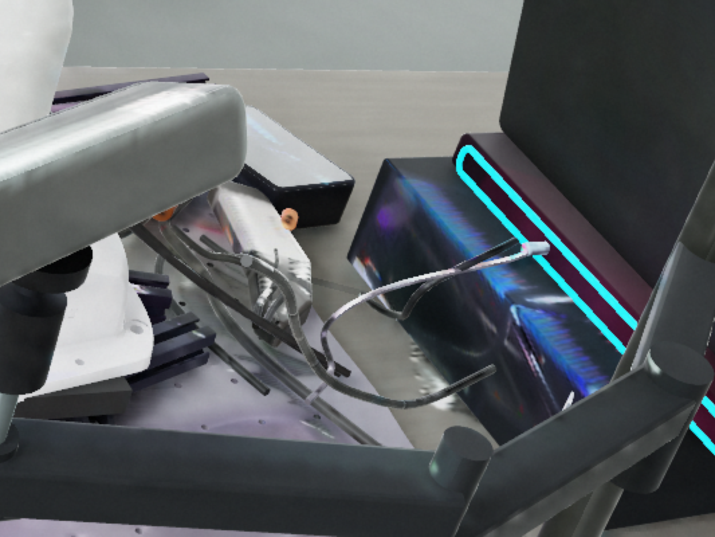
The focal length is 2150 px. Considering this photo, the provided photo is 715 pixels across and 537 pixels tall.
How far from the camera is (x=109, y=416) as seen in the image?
1.266 metres

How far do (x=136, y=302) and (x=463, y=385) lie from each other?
1.271ft

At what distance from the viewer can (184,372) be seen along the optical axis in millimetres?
1343

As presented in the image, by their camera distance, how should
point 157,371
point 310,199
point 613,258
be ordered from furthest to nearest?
point 310,199 → point 613,258 → point 157,371

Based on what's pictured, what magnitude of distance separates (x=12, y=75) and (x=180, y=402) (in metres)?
0.288

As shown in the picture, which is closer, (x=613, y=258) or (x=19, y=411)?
(x=19, y=411)

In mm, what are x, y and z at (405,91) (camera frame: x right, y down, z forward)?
(40, -146, 1786)

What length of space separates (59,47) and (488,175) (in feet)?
1.398

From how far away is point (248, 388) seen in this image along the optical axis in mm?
1357

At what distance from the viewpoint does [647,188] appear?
137.3 cm

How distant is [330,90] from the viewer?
174.6 cm

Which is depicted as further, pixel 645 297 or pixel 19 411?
pixel 645 297

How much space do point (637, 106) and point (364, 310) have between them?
253 millimetres

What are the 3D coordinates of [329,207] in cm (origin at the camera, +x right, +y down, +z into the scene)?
(-2.0, -4.4, 155.4)

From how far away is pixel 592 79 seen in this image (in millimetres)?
1400

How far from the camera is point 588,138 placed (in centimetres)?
141.9

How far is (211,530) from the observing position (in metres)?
1.232

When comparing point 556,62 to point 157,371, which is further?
point 556,62

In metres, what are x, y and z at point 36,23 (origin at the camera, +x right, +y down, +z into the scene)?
(-0.165, -0.126, 1.110)

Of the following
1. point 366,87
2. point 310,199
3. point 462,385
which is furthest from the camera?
point 366,87

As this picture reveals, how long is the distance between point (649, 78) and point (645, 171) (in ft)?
0.204

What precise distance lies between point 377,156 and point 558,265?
11.80 inches

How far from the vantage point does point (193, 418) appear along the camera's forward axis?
1314mm
